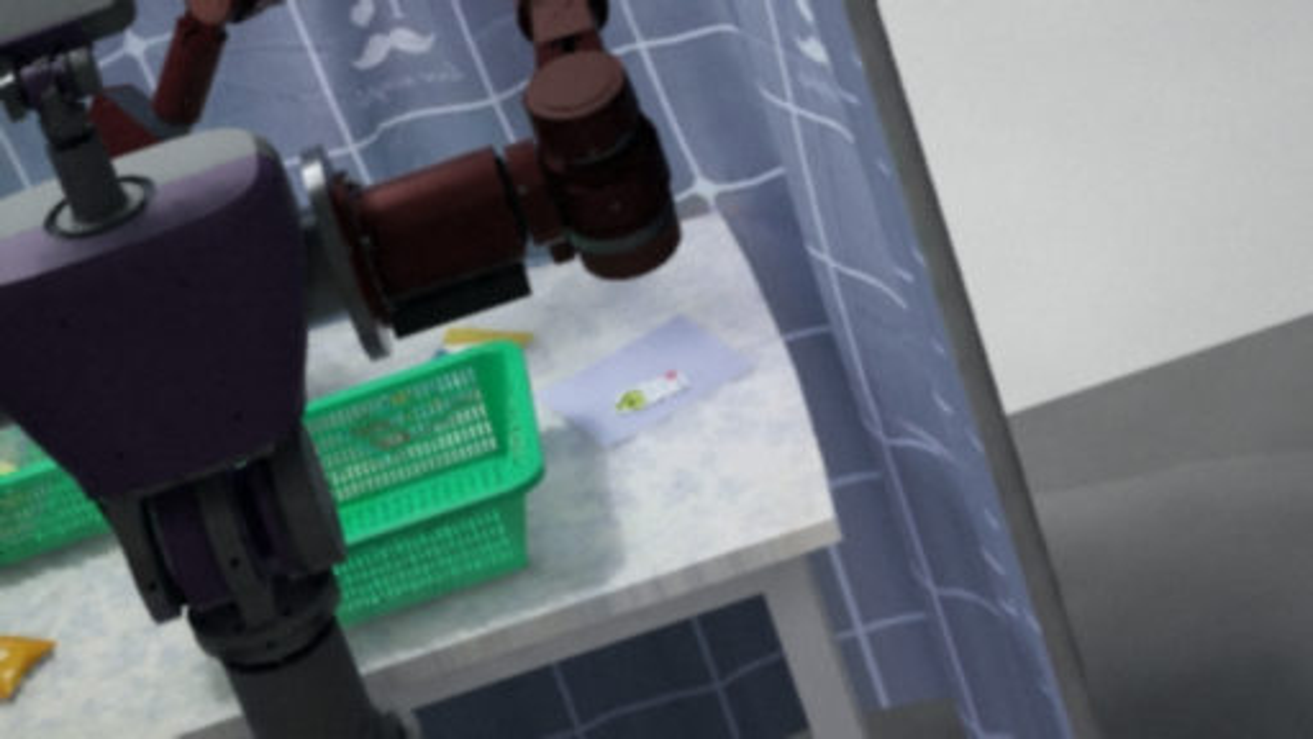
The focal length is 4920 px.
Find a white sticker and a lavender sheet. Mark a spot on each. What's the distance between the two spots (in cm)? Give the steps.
White sticker: at (657, 388), depth ≈ 439.0 cm
Lavender sheet: at (568, 396), depth ≈ 442.6 cm
Offset in the image plane ≈ 8.1 cm
Depth offset = 442.6 − 439.0 = 3.6 cm
Total distance = √(offset in the image plane² + depth offset²) = √(8.1² + 3.6²) = 8.9 cm
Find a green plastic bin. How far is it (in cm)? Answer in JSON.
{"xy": [426, 550], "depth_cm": 426.9}
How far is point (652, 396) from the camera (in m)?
4.38
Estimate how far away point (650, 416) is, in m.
4.36
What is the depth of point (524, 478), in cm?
413.4
